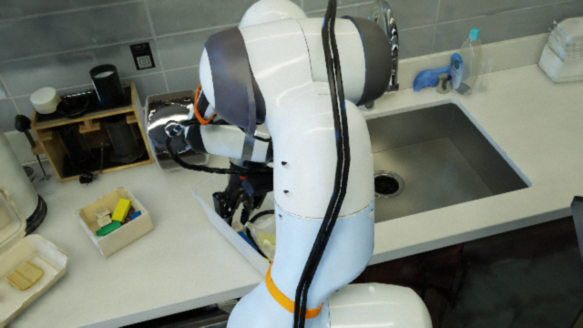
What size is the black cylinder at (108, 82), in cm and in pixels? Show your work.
Real span ≈ 10.7 cm
Opposite edges: (104, 64), (113, 105)
Span in the image = sqrt((113 - 104)^2 + (105 - 64)^2) = 42 px
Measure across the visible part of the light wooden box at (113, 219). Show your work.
Real span ≈ 13.9 cm
Opposite edges: (88, 235), (141, 204)
Span in the image = sqrt((141 - 88)^2 + (235 - 204)^2) = 61 px
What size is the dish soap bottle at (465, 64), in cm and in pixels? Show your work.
Real span ≈ 17.9 cm
Opposite edges: (462, 95), (468, 38)
Span in the image = sqrt((468 - 462)^2 + (95 - 38)^2) = 57 px
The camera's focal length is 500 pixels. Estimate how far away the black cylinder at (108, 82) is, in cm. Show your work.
Distance = focal length * real span / span in the image = 500 * 10.7 / 42 = 127.4 cm
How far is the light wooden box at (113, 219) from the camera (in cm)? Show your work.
Distance = focal length * real span / span in the image = 500 * 13.9 / 61 = 113.9 cm
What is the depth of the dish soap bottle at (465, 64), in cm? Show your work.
Distance = focal length * real span / span in the image = 500 * 17.9 / 57 = 157.0 cm
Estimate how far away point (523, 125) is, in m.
1.426
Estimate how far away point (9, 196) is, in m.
1.092
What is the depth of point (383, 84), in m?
0.556
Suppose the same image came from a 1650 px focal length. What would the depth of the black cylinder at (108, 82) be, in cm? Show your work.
Distance = focal length * real span / span in the image = 1650 * 10.7 / 42 = 420.4 cm
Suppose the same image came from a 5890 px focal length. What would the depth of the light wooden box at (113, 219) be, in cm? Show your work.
Distance = focal length * real span / span in the image = 5890 * 13.9 / 61 = 1342.1 cm
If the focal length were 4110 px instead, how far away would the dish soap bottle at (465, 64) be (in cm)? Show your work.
Distance = focal length * real span / span in the image = 4110 * 17.9 / 57 = 1290.7 cm
